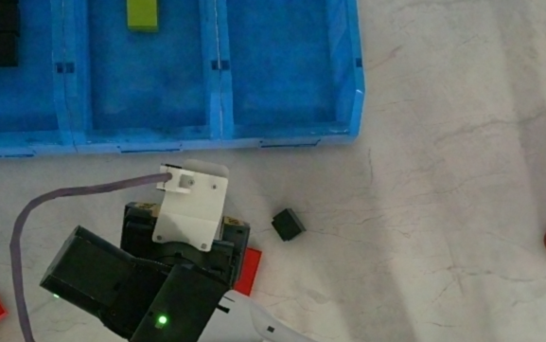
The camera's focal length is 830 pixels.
**Question:** Find the depth of the green block near (135, 2). (in centimetres) Use a full sentence.
**Answer:** Relative to the camera, the green block near (135, 2) sits at a depth of 95 cm.

**Question:** please estimate depth for point (110, 315)
(in centimetres) Use a full sentence.
**Answer:** From the viewpoint of this photo, point (110, 315) is 64 cm away.

**Question:** What's the camera depth reading for the blue container near (115, 110), in centimetres? Use a full sentence.
**Answer:** The blue container near (115, 110) has a depth from the camera of 96 cm.

**Question:** how far away is point (494, 4) from the camera in this shot
(in centimetres) Tell me briefly.
**Answer:** The image puts point (494, 4) at a depth of 104 cm.

**Question:** Are the camera and the blue bin near (314, 53) more than 200 cm apart? Yes or no?
**Answer:** no

**Question:** What's the straight distance from the green block near (135, 2) over to the blue bin near (314, 53), in centimetres? Use a full sentence.
**Answer:** Measured point to point, the green block near (135, 2) and the blue bin near (314, 53) are 21 cm apart.

